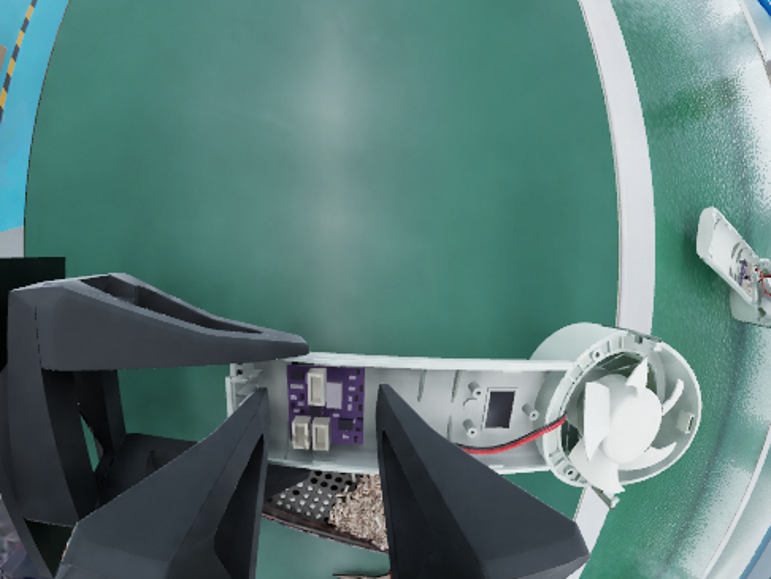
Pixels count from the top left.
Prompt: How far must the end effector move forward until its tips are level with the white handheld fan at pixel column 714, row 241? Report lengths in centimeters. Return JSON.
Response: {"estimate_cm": 8.0}

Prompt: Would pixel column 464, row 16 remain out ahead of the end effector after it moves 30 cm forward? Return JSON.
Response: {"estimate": false}

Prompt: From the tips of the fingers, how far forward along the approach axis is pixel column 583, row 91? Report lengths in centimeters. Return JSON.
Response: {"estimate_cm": 13.5}

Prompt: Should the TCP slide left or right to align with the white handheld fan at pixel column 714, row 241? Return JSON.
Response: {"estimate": "right"}

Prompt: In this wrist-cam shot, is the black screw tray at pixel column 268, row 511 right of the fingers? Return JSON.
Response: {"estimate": false}

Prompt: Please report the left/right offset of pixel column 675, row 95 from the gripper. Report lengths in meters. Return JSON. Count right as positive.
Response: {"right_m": 0.298}

